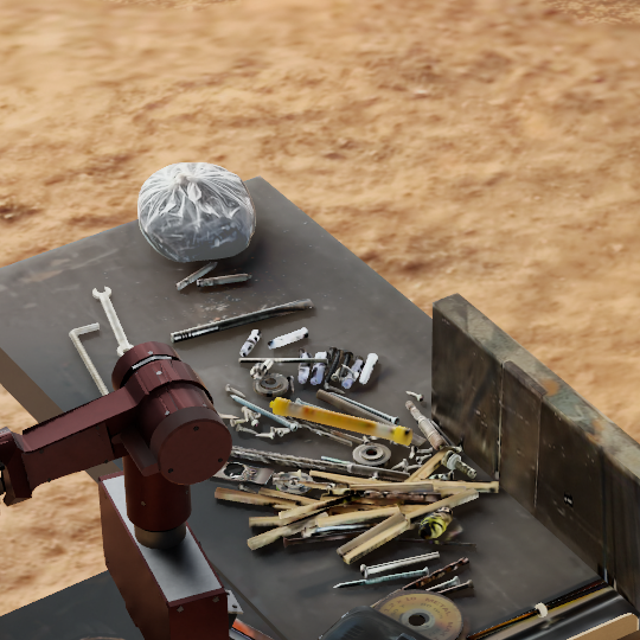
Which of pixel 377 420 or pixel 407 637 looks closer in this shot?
pixel 407 637

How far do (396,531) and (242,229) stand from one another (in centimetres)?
44.9

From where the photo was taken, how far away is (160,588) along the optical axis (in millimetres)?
2142

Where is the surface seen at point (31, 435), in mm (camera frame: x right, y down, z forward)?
(-195, 78, 2061)

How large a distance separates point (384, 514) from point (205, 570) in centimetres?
37.6

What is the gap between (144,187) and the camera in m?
2.85

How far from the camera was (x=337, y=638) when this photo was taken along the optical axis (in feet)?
7.67

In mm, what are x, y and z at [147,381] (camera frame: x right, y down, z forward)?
(-117, 41, 2066)

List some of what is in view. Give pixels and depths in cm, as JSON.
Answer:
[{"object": "yellow tube", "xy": [293, 411], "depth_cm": 261.3}, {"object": "yellow black striped cylinder", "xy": [445, 517], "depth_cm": 249.3}, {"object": "wooden strip", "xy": [357, 539], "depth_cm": 247.8}]

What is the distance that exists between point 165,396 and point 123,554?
0.692ft

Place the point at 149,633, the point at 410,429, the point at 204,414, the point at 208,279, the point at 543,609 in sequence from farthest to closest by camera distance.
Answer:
the point at 208,279 > the point at 410,429 > the point at 543,609 > the point at 149,633 > the point at 204,414

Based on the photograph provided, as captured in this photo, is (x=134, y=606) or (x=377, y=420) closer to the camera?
(x=134, y=606)

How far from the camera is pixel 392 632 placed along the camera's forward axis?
2.35m

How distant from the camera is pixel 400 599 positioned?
2421 mm

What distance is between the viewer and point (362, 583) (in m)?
2.44

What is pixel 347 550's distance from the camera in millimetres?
2470

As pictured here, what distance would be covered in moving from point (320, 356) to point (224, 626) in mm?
569

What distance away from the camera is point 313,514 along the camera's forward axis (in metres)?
2.50
